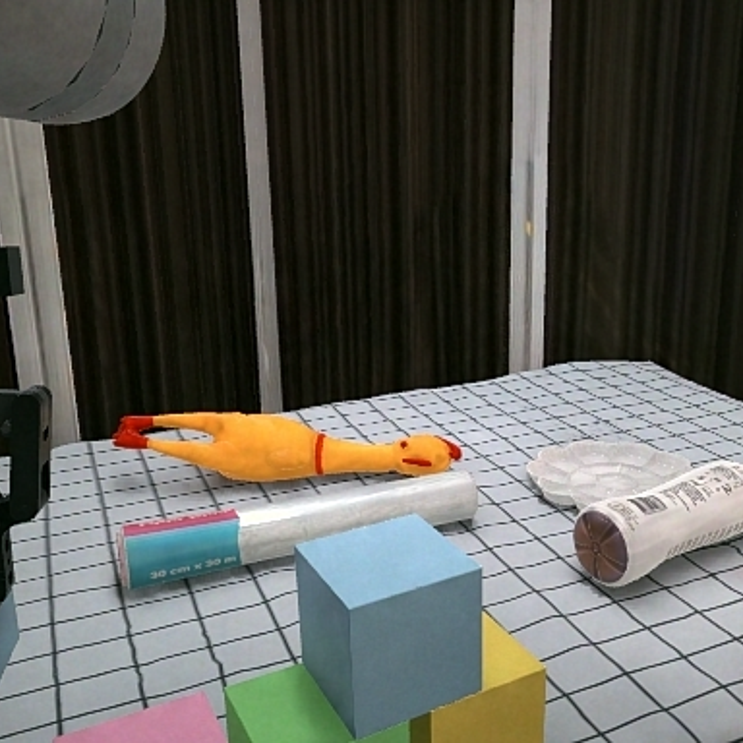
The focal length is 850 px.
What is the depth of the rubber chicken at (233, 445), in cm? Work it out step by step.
Actual size ≈ 32.9 cm
Edge pixels: (114, 438), (452, 460)
Size in pixels = √((452 − 114)² + (460 − 438)²) = 339 px
Depth = focal length × actual size ÷ size in pixels = 850 × 32.9 ÷ 339 = 82.5 cm
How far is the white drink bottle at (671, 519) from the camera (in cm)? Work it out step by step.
Actual size ≈ 5.6 cm
Edge pixels: (660, 485), (683, 553)
Size in pixels = √((683 − 660)² + (553 − 485)²) = 72 px
Depth = focal length × actual size ÷ size in pixels = 850 × 5.6 ÷ 72 = 66.1 cm
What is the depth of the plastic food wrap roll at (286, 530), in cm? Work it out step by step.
Actual size ≈ 29.6 cm
Edge pixels: (118, 559), (477, 499)
Size in pixels = √((477 − 118)² + (559 − 499)²) = 364 px
Depth = focal length × actual size ÷ size in pixels = 850 × 29.6 ÷ 364 = 69.1 cm
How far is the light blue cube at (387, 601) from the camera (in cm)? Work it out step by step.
Actual size ≈ 9.6 cm
Edge pixels: (368, 526), (418, 715)
Size in pixels = √((418 − 368)² + (715 − 526)²) = 196 px
Depth = focal length × actual size ÷ size in pixels = 850 × 9.6 ÷ 196 = 41.6 cm
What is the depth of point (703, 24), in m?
1.248
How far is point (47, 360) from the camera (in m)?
1.053
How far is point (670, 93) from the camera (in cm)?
127.4
